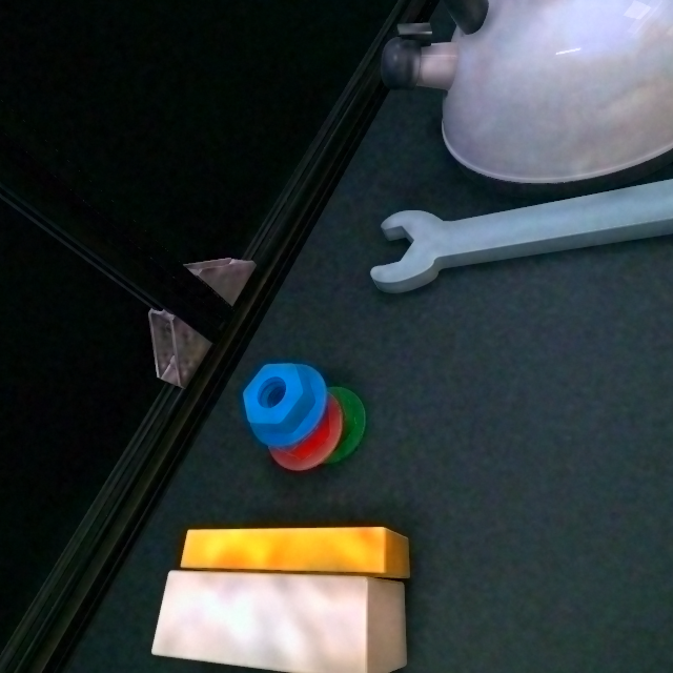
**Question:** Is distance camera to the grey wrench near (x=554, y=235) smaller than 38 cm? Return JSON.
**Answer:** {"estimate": true}

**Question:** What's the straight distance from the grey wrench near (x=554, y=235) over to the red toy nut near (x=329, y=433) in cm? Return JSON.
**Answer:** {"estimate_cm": 12.2}

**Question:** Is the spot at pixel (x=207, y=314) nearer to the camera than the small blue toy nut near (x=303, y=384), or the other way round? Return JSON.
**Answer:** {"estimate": "small blue toy nut near (x=303, y=384)"}

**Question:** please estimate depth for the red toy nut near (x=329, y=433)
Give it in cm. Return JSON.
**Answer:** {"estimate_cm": 16.4}

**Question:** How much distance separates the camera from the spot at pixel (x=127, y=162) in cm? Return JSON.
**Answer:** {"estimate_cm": 18.5}

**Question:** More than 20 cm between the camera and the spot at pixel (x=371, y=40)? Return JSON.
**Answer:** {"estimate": true}

